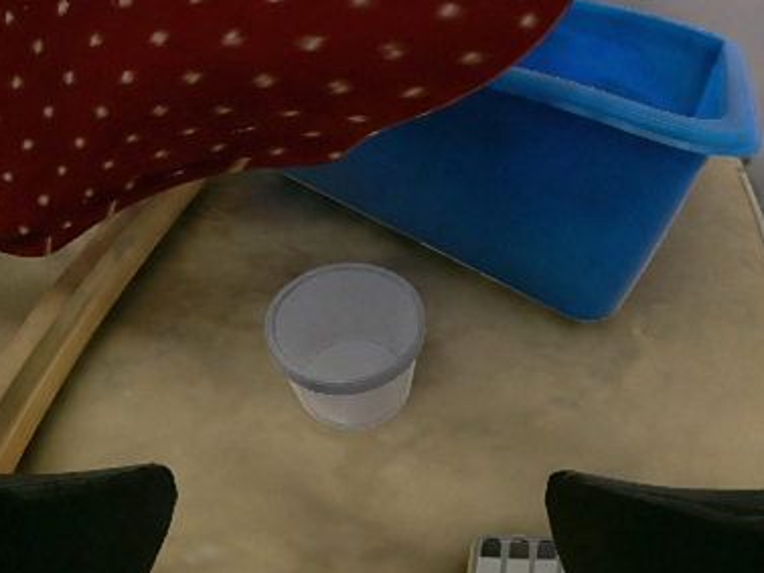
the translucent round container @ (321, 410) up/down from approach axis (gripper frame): down: 4.5 cm
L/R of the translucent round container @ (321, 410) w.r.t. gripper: left
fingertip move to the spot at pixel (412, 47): right: 1.1 cm, up: 8.5 cm, forward: 2.8 cm
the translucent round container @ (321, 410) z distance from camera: 16.3 cm
